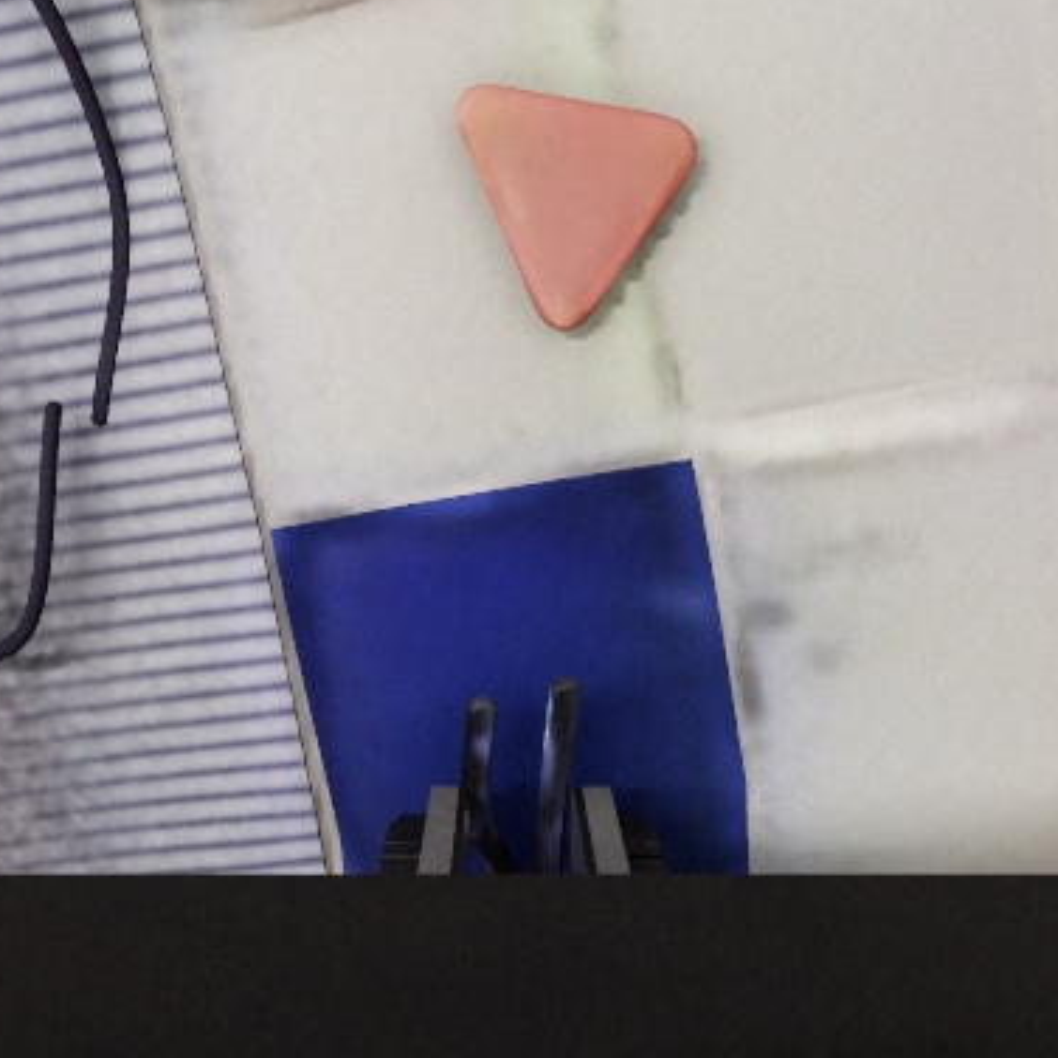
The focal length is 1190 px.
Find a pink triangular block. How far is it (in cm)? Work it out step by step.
Pixel: (547, 195)
Edges: (496, 219), (692, 135)
Apparent size = √((692 − 496)² + (219 − 135)²) = 213 px
Physical size ≈ 3.7 cm
Distance from the camera = focal length × physical size / apparent size = 1190 × 3.7 / 213 = 20.7 cm
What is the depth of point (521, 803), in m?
0.24
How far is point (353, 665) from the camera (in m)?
0.23
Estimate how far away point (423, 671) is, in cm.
23.1
